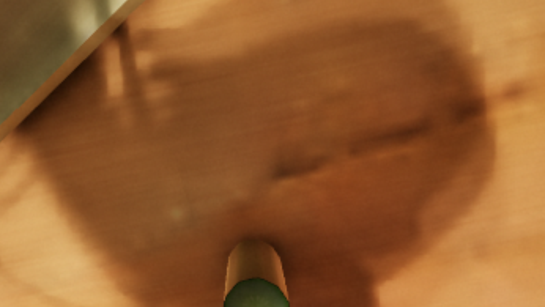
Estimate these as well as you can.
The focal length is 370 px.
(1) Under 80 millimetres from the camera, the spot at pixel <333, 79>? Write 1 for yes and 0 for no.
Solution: 0
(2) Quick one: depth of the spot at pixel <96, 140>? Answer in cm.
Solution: 17.4 centimetres
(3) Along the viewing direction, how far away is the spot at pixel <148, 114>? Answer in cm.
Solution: 17.4 centimetres
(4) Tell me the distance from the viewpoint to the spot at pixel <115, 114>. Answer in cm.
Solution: 17.3 centimetres
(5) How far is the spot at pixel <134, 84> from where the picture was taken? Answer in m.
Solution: 0.171 metres
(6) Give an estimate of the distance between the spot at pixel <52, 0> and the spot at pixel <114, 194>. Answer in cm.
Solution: 9.1 centimetres
